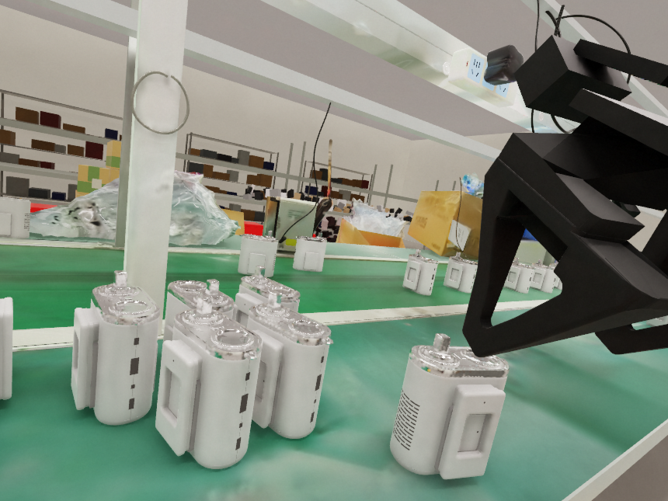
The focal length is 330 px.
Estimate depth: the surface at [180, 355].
Roughly 0.193 m

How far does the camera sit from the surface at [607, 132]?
Roughly 0.129 m

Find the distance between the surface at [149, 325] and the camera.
Roughly 0.217 m

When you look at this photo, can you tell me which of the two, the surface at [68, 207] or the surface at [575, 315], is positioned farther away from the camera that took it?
The surface at [68, 207]

